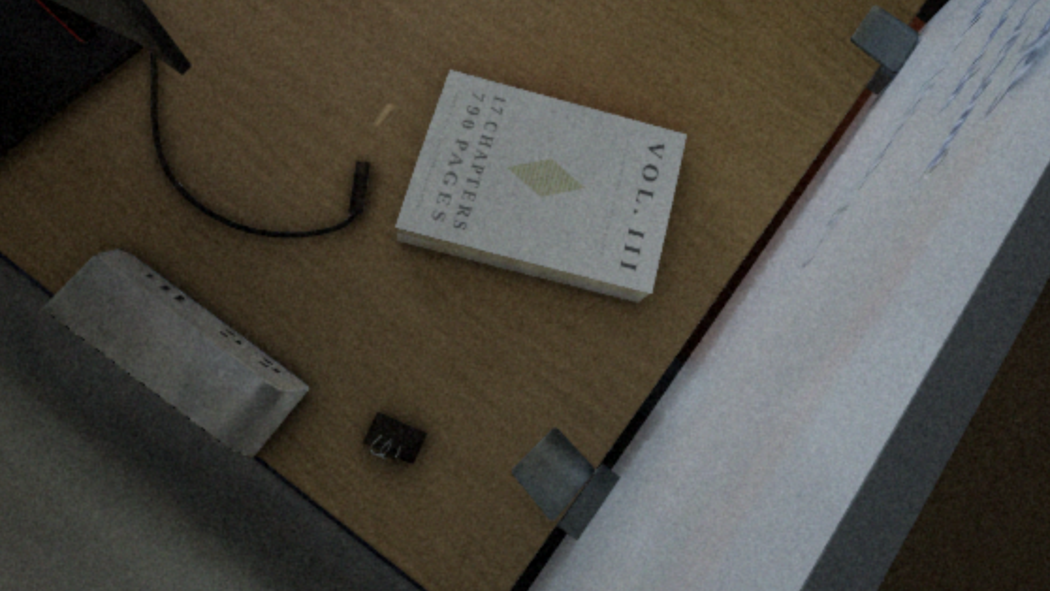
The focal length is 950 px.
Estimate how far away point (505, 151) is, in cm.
81.5
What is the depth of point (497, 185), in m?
0.802
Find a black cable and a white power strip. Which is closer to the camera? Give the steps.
Black cable: pixel (356, 204), depth ≈ 81.5 cm
White power strip: pixel (138, 303), depth ≈ 71.3 cm
Compare the depths: 71.3 < 81.5
Closer: white power strip
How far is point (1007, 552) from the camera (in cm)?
84.3
